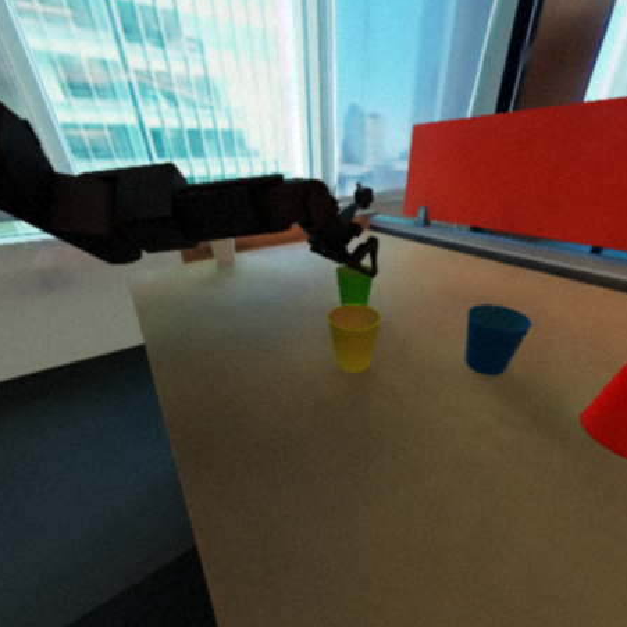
Depth ordering question: the point at (x=9, y=524) in front of the yellow plastic cup @ (x=351, y=348) relative to the camera? (yes/no) No
Pick the farther one: the point at (x=366, y=420) or the point at (x=89, y=555). The point at (x=89, y=555)
dist the yellow plastic cup @ (x=351, y=348) to the point at (x=64, y=395)? (in m) 1.748 m
Which object lies further away from the lens, the point at (x=572, y=583) or the blue plastic cup @ (x=483, y=353)? The blue plastic cup @ (x=483, y=353)
Estimate, in the real 3D scene, the distance from the blue plastic cup @ (x=483, y=353) to the point at (x=366, y=420). (in m) 0.192 m
The point at (x=64, y=395): how much farther than the point at (x=189, y=572)? (in m) 0.877 m
I want to know how far the point at (x=312, y=467) is from the camera. (in m) 0.297 m
